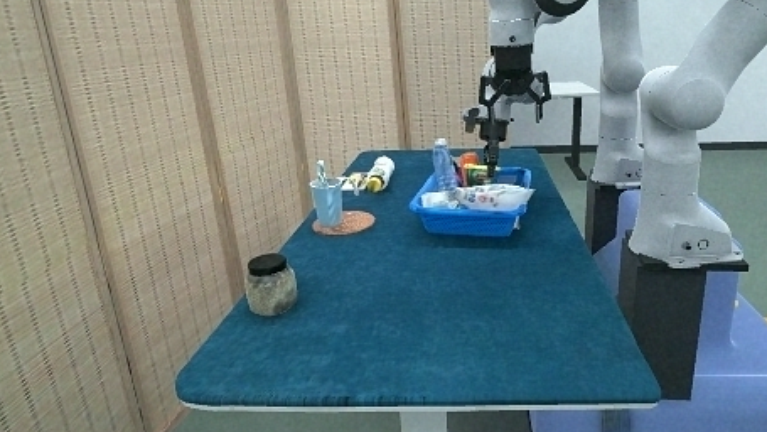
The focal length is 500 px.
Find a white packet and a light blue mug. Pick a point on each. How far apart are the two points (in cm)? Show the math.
White packet: pixel (499, 193), depth ≈ 113.0 cm
Light blue mug: pixel (326, 205), depth ≈ 124.1 cm
Difference in the image plane ≈ 42.1 cm
Depth difference = 124.1 − 113.0 = 11.1 cm
Total distance = √(difference in the image plane² + depth difference²) = √(42.1² + 11.1²) = 43.5 cm
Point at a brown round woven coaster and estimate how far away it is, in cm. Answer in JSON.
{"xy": [349, 226], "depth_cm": 126.7}
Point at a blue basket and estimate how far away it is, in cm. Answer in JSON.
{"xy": [462, 226], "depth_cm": 119.0}
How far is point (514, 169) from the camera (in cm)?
145.8
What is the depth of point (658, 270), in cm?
104.1
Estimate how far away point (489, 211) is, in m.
1.138
